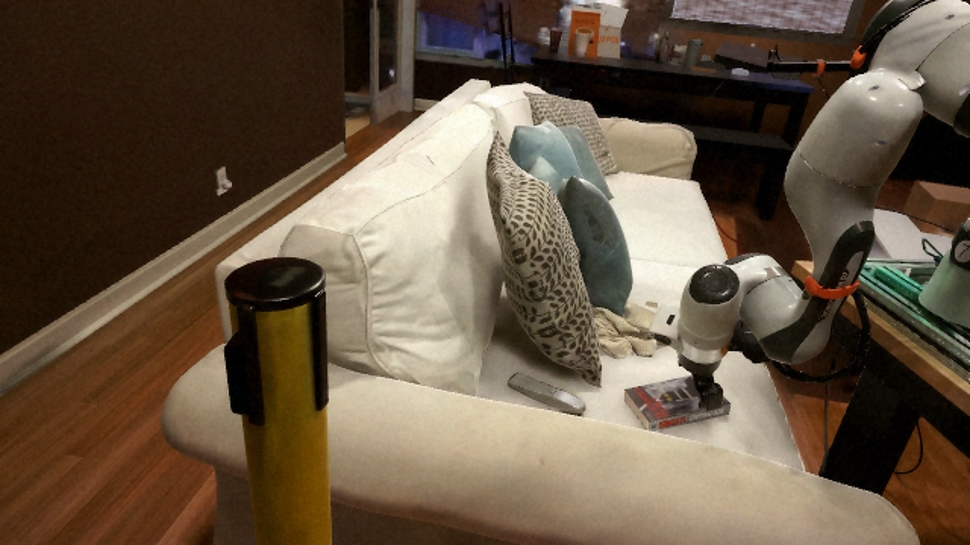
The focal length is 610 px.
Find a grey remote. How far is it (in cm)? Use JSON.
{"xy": [543, 391], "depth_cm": 121.8}
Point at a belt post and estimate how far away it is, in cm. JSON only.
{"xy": [293, 347], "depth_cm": 41.6}
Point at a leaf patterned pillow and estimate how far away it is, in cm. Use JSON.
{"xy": [552, 271], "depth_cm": 114.0}
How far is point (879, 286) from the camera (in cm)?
112.3
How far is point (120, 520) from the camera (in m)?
1.439
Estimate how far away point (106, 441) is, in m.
1.660
